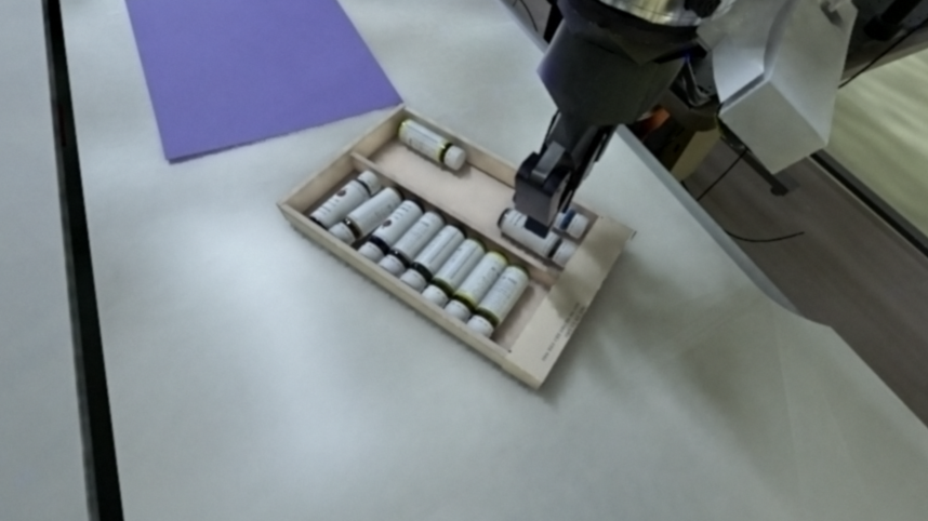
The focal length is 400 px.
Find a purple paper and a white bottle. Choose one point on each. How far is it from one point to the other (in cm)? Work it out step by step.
Purple paper: at (200, 47), depth ≈ 50.3 cm
White bottle: at (466, 296), depth ≈ 34.1 cm
Offset across the image ≈ 45.5 cm
Depth offset = 50.3 - 34.1 = 16.2 cm
Straight-line distance = sqrt(offset across the image^2 + depth offset^2) = sqrt(45.5^2 + 16.2^2) = 48.3 cm
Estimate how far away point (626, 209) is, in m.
0.44
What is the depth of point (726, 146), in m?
1.61
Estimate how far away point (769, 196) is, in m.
1.50
